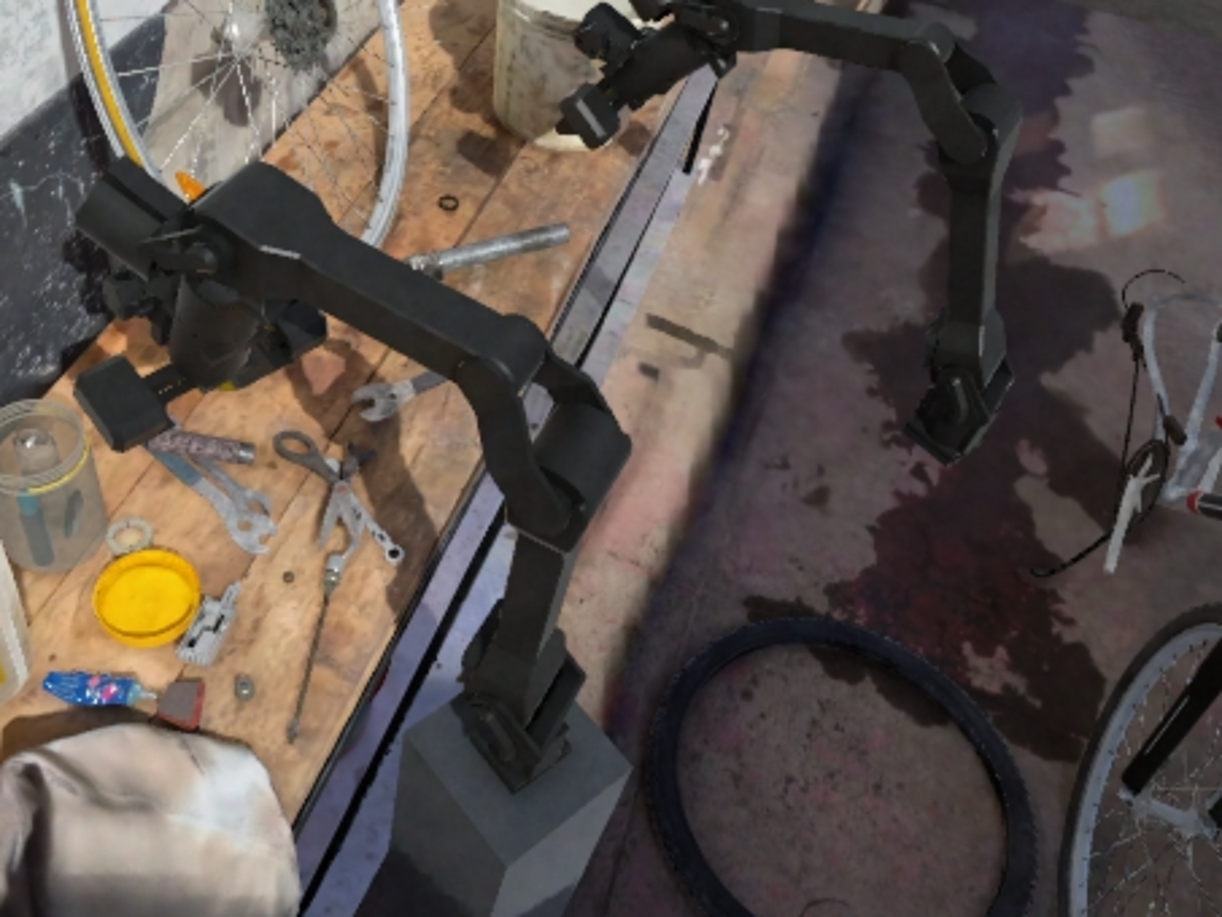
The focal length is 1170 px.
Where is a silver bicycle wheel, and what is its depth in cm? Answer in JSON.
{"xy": [95, 66], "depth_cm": 98.5}
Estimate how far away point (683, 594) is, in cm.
224.3
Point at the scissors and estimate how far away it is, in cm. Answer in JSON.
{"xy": [325, 470], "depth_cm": 114.5}
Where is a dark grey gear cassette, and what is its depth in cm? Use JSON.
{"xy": [298, 20], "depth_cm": 117.8}
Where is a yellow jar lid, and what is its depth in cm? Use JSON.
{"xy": [171, 592], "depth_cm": 105.5}
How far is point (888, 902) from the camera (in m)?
1.887
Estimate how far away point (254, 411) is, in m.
1.209
